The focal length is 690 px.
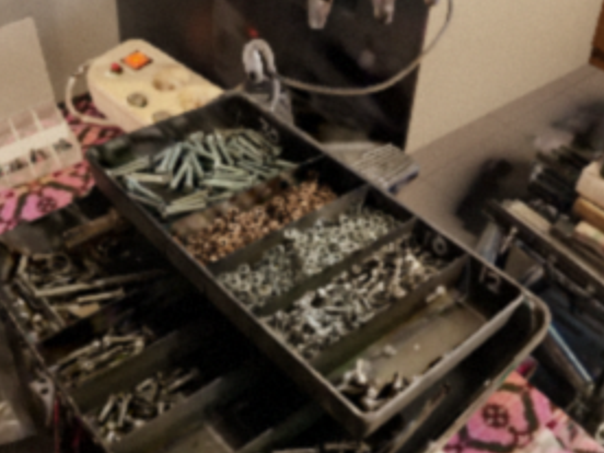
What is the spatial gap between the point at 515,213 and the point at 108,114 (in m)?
0.817

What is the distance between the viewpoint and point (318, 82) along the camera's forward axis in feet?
2.555

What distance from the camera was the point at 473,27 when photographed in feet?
5.796

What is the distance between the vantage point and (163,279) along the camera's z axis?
43.6cm

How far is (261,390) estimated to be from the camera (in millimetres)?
407

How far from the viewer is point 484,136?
198.7 centimetres

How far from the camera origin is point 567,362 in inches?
51.09

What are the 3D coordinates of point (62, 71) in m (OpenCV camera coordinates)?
(-0.406, -0.261, 1.097)

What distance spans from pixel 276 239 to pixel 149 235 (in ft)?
0.272

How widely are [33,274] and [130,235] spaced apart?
7.9 cm

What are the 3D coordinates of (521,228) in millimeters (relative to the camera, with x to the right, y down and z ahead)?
(399, 3, 1206)

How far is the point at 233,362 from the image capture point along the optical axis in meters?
0.421

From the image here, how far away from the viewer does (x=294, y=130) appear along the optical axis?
0.518m

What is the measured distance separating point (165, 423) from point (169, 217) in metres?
0.152

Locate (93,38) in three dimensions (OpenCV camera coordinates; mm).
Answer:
(-355, -316, 1098)

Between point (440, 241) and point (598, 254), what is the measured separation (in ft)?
2.653

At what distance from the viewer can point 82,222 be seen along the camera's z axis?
1.626 ft
